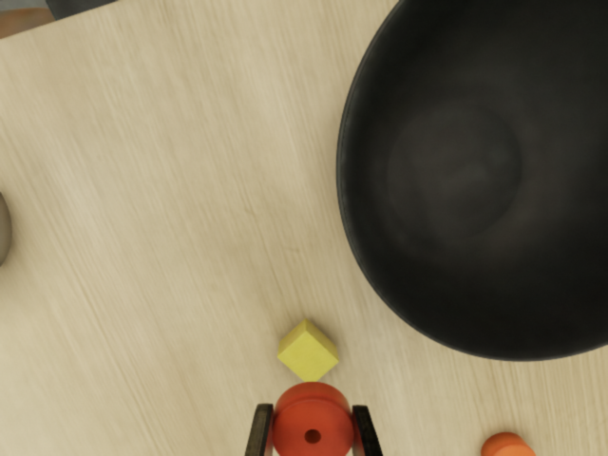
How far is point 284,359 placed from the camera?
0.164 meters

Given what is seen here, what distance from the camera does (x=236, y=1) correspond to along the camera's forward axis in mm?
143

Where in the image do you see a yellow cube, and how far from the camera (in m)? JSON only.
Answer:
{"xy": [311, 342], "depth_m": 0.162}

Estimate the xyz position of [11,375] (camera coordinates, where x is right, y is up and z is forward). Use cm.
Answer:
(-22.0, -11.1, 18.3)

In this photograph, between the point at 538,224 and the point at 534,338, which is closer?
the point at 534,338

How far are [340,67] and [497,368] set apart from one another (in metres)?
0.242

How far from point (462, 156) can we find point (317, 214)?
0.100 m

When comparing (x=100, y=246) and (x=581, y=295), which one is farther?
(x=100, y=246)

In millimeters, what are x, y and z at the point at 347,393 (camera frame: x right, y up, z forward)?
(33, -128, 188)

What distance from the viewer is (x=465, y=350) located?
107mm

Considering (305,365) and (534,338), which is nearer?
(534,338)

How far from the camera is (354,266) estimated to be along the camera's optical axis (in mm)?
171

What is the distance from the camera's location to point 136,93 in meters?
0.151

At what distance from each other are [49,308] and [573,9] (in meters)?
0.349

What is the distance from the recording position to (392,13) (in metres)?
0.085

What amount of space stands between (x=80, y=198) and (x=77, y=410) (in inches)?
6.53

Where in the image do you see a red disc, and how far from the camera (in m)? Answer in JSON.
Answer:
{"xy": [327, 416], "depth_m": 0.104}

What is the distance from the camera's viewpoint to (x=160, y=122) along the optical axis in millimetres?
154

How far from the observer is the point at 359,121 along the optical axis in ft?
0.420
